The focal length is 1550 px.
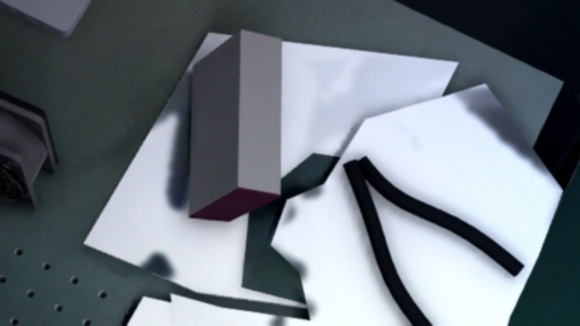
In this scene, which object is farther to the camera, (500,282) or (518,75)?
(518,75)

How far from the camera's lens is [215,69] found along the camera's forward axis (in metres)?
1.224

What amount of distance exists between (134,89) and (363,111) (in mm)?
188

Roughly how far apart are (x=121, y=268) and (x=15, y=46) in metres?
0.210

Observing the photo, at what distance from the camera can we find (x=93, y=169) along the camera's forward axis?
1246mm

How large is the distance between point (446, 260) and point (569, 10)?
1042 mm

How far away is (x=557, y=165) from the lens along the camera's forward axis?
71.53 inches

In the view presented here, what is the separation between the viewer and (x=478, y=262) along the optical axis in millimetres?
1217

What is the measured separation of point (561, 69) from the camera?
7.051 ft

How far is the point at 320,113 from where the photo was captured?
4.157 ft

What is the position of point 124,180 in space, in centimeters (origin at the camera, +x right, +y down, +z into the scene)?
(-13.2, 1.4, 123.9)

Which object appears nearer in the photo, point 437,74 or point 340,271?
point 340,271

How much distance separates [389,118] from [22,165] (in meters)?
0.302

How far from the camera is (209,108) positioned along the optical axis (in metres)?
1.223

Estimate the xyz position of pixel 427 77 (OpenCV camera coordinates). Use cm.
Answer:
(11.4, -7.1, 128.3)

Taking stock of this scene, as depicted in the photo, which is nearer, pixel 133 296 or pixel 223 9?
pixel 133 296

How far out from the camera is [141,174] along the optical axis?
1242 millimetres
